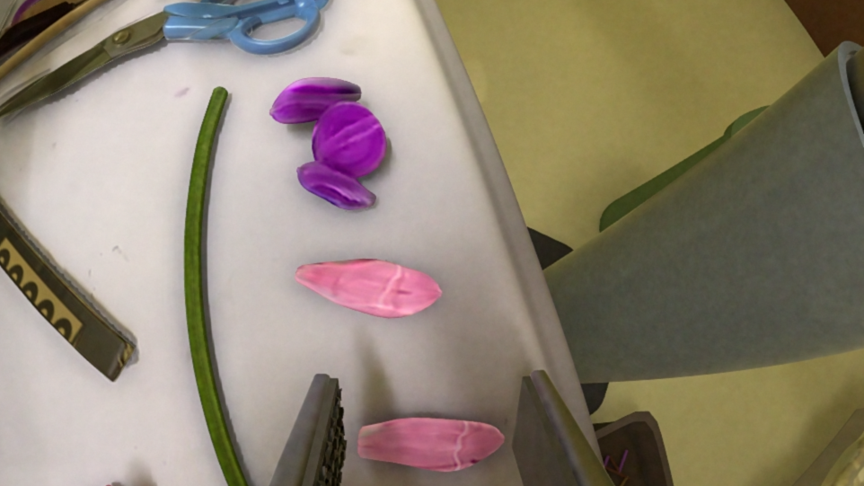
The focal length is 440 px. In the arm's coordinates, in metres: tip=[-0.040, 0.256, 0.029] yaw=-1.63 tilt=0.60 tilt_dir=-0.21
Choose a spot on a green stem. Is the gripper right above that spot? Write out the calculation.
Green stem: pixel (227, 457)
Where the gripper would land: (409, 404)
Error right in the picture ≈ -0.065 m
Error up in the picture ≈ -0.022 m
Picture right, in the arm's axes = (cos(yaw), sin(yaw)) = (cos(-1.63), sin(-1.63)) = (-0.059, -0.998)
Picture up, in the arm's axes = (-sin(yaw), cos(yaw)) = (0.998, -0.059)
Move = error right · picture right + error up · picture up = -0.065 · (-0.059, -0.998) + (-0.022) · (0.998, -0.059) = (-0.018, 0.066) m
Goal = tip + move = (-0.040, 0.256) + (-0.018, 0.066) = (-0.058, 0.322) m
Distance to move = √((-0.018)² + 0.066²) = 0.068 m
Lined up (within 0.02 m)? 0.068 ≥ 0.02, so no
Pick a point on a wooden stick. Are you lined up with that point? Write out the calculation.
Wooden stick: pixel (71, 15)
Where the gripper would land: (409, 404)
Error right in the picture ≈ -0.203 m
Error up in the picture ≈ 0.191 m
Picture right, in the arm's axes = (cos(yaw), sin(yaw)) = (cos(-1.63), sin(-1.63)) = (-0.059, -0.998)
Picture up, in the arm's axes = (-sin(yaw), cos(yaw)) = (0.998, -0.059)
Move = error right · picture right + error up · picture up = -0.203 · (-0.059, -0.998) + 0.191 · (0.998, -0.059) = (0.203, 0.191) m
Goal = tip + move = (-0.040, 0.256) + (0.203, 0.191) = (0.163, 0.447) m
Distance to move = √(0.203² + 0.191²) = 0.279 m
Lined up (within 0.02 m)? 0.279 ≥ 0.02, so no
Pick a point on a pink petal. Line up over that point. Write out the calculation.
Pink petal: pixel (392, 292)
Where the gripper would land: (409, 404)
Error right in the picture ≈ -0.006 m
Error up in the picture ≈ 0.042 m
Picture right, in the arm's axes = (cos(yaw), sin(yaw)) = (cos(-1.63), sin(-1.63)) = (-0.059, -0.998)
Picture up, in the arm's axes = (-sin(yaw), cos(yaw)) = (0.998, -0.059)
Move = error right · picture right + error up · picture up = -0.006 · (-0.059, -0.998) + 0.042 · (0.998, -0.059) = (0.042, 0.004) m
Goal = tip + move = (-0.040, 0.256) + (0.042, 0.004) = (0.002, 0.260) m
Distance to move = √(0.042² + 0.004²) = 0.042 m
Lined up already (within 0.02 m)? 0.042 ≥ 0.02, so no
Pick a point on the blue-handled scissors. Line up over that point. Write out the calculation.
Blue-handled scissors: pixel (205, 14)
Where the gripper would land: (409, 404)
Error right in the picture ≈ -0.105 m
Error up in the picture ≈ 0.175 m
Picture right, in the arm's axes = (cos(yaw), sin(yaw)) = (cos(-1.63), sin(-1.63)) = (-0.059, -0.998)
Picture up, in the arm's axes = (-sin(yaw), cos(yaw)) = (0.998, -0.059)
Move = error right · picture right + error up · picture up = -0.105 · (-0.059, -0.998) + 0.175 · (0.998, -0.059) = (0.181, 0.094) m
Goal = tip + move = (-0.040, 0.256) + (0.181, 0.094) = (0.141, 0.350) m
Distance to move = √(0.181² + 0.094²) = 0.204 m
Lined up already (within 0.02 m)? 0.204 ≥ 0.02, so no
